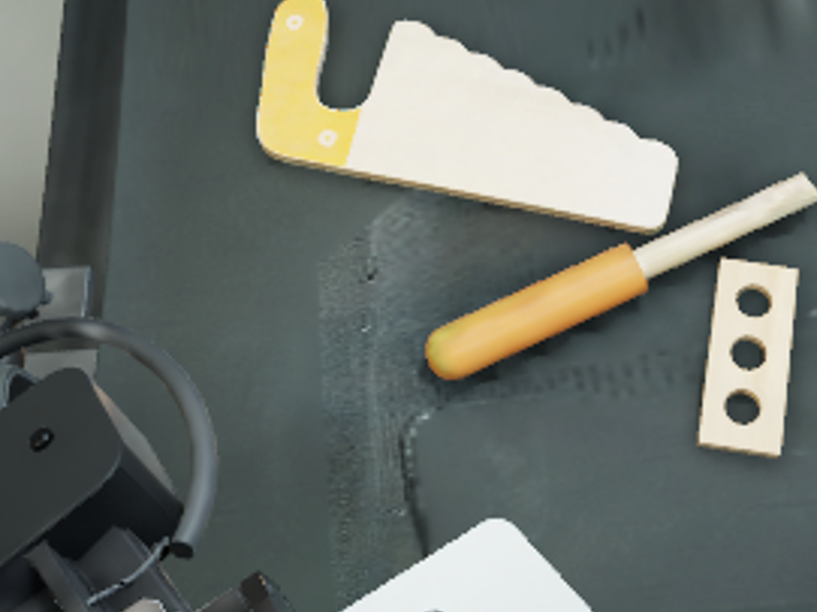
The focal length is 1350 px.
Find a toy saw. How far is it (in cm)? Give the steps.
Pixel: (429, 131)
Edges: (265, 71), (671, 153)
Apparent size = √((671 - 265)² + (153 - 71)²) = 414 px
Actual size ≈ 16.6 cm
Distance = focal length × actual size / apparent size = 1350 × 16.6 / 414 = 54.1 cm
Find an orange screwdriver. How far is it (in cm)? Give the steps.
Pixel: (607, 275)
Edges: (428, 362), (813, 186)
Apparent size = √((813 - 428)² + (362 - 186)²) = 423 px
Actual size ≈ 15.7 cm
Distance = focal length × actual size / apparent size = 1350 × 15.7 / 423 = 50.1 cm
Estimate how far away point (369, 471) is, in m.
0.473
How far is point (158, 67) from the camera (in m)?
0.552
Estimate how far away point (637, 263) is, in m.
0.488
